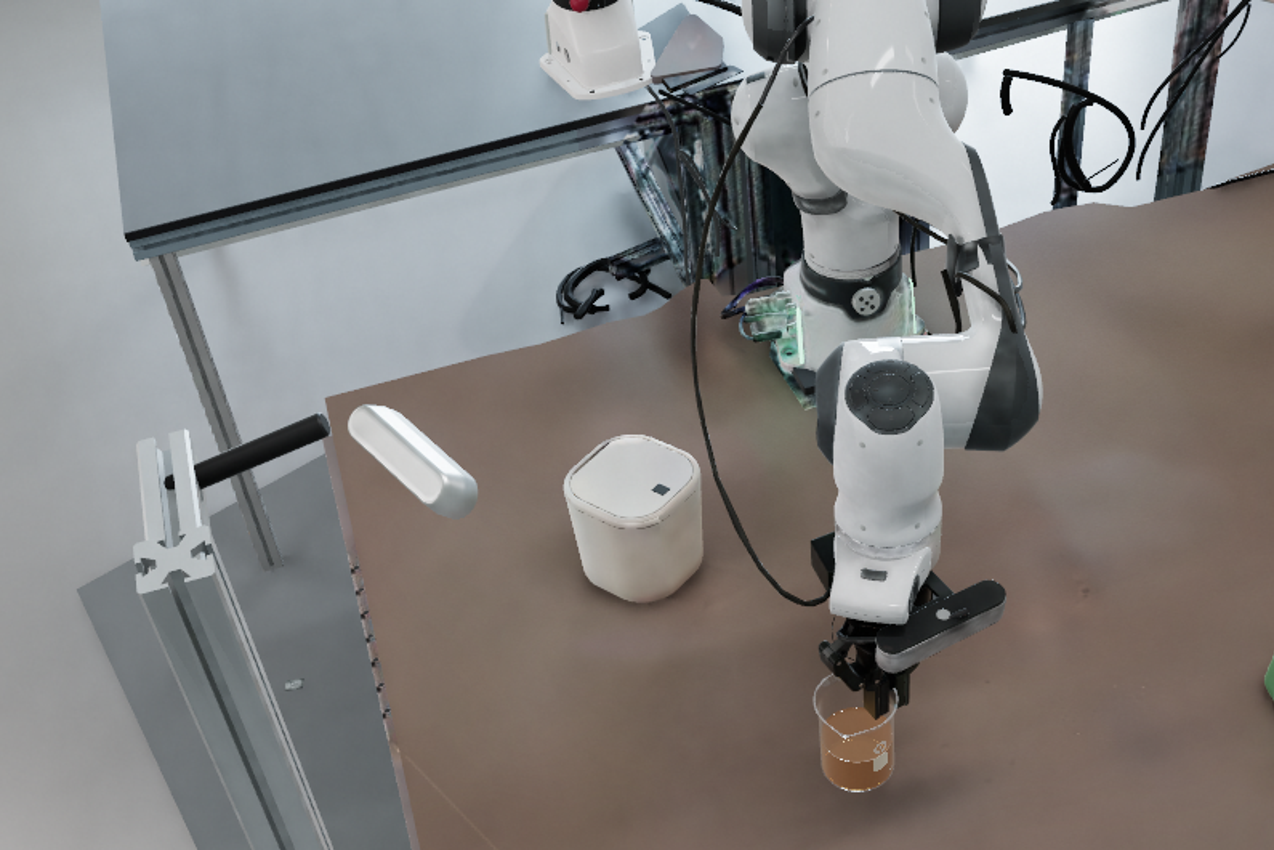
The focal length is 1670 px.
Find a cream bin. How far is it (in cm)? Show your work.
Pixel: (630, 523)
Edge pixels: (631, 434), (636, 602)
Apparent span = √((636 - 631)² + (602 - 434)²) = 168 px
Actual span ≈ 18.4 cm
Depth = focal length · actual span / apparent span = 1670 · 18.4 / 168 = 182.9 cm
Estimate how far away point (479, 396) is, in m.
2.14
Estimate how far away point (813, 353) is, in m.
2.04
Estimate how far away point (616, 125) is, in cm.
262.6
